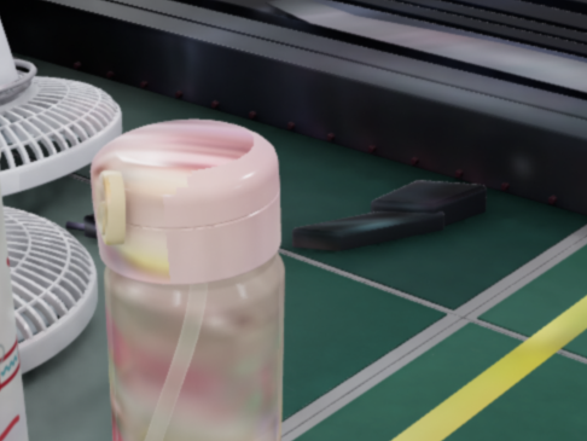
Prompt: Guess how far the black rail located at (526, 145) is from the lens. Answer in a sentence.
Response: I'd say 1063mm.

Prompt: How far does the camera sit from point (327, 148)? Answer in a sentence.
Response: That's 1163mm.

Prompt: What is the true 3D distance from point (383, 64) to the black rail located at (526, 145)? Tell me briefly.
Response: Around 152mm, point to point.

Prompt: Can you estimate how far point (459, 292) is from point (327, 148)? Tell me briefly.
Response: Looks like 245mm.

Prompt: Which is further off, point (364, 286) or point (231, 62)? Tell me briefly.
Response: Looks like point (231, 62).

